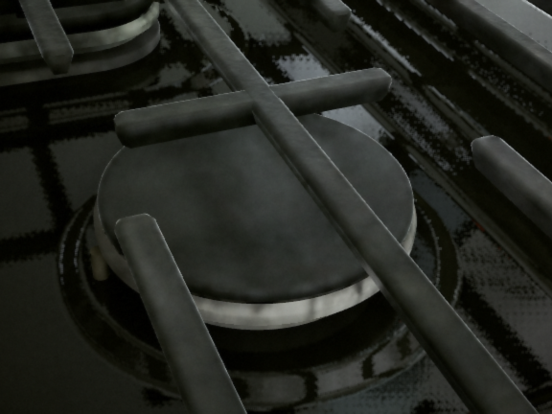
Along the camera's viewing axis, the point at (x=64, y=217) is 11.2 inches out.
In this image, the depth of the stove grate at (x=408, y=296) is roughly 6.6 inches.
In the real scene, the stove grate at (x=408, y=296) and the point at (x=303, y=134) are separated by 2.6 inches, point to point.
A string stretched from the point at (x=295, y=213) to the point at (x=73, y=368) would measure 3.2 inches.
